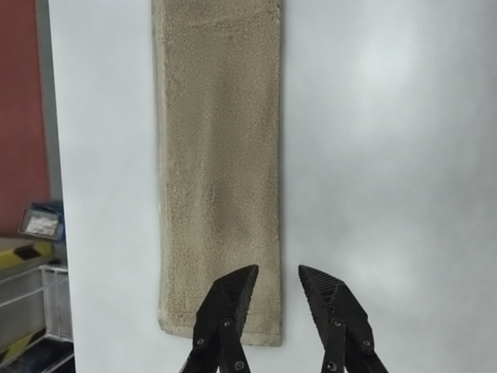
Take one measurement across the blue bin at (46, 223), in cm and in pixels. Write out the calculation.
True size ≈ 25.9 cm
Opposite edges: (41, 238), (49, 202)
Size in pixels = √((49 - 41)² + (238 - 202)²) = 37 px
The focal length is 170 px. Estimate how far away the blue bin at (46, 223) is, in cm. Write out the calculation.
Depth = focal length × true size / size in pixels = 170 × 25.9 / 37 = 119.0 cm
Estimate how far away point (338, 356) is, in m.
0.082
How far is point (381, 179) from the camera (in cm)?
20.0
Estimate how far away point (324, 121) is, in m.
0.206
